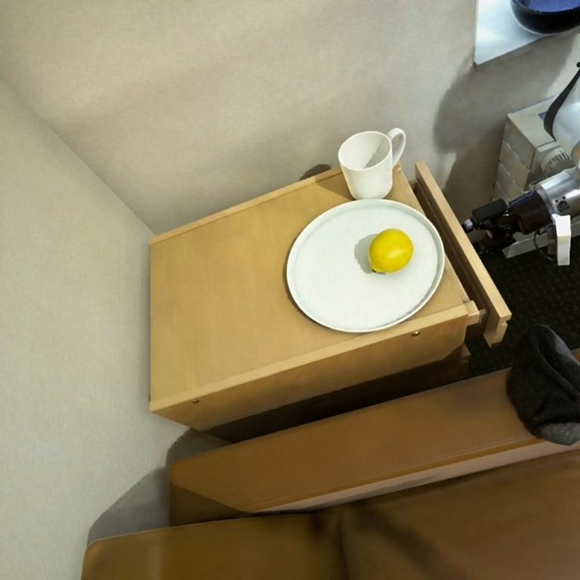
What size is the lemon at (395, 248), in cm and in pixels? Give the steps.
Actual span ≈ 7.1 cm
Opposite edges: (367, 255), (412, 245)
Span in pixels = √((412 − 367)² + (255 − 245)²) = 46 px
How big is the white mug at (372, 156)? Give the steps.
Actual span ≈ 11.7 cm
Opposite edges: (370, 131), (377, 198)
Span in pixels = √((377 − 370)² + (198 − 131)²) = 67 px
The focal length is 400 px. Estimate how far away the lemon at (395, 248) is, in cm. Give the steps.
Depth = focal length × actual span / span in pixels = 400 × 7.1 / 46 = 61.7 cm
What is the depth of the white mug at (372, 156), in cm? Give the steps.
Depth = focal length × actual span / span in pixels = 400 × 11.7 / 67 = 69.9 cm
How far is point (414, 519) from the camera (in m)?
0.727
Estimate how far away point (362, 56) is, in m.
0.747
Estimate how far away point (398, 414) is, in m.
0.595
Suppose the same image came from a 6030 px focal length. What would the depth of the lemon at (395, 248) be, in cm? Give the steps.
Depth = focal length × actual span / span in pixels = 6030 × 7.1 / 46 = 930.7 cm
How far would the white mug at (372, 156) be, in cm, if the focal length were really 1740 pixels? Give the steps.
Depth = focal length × actual span / span in pixels = 1740 × 11.7 / 67 = 303.9 cm
